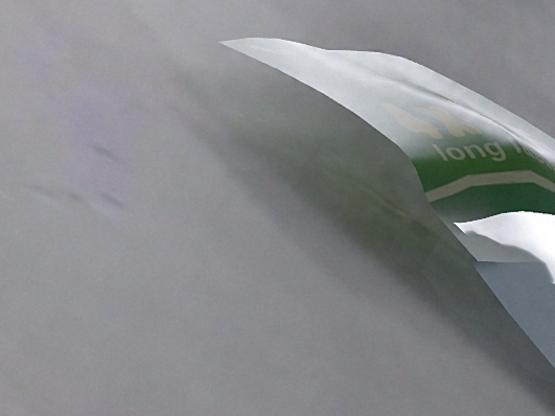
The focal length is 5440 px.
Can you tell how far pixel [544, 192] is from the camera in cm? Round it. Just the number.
67
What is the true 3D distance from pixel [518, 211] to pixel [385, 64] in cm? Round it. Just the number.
4
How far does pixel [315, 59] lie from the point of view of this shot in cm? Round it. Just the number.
67
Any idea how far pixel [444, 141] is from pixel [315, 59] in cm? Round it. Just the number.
2
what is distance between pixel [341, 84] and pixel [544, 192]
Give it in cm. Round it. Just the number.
3
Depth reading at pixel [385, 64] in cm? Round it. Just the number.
69
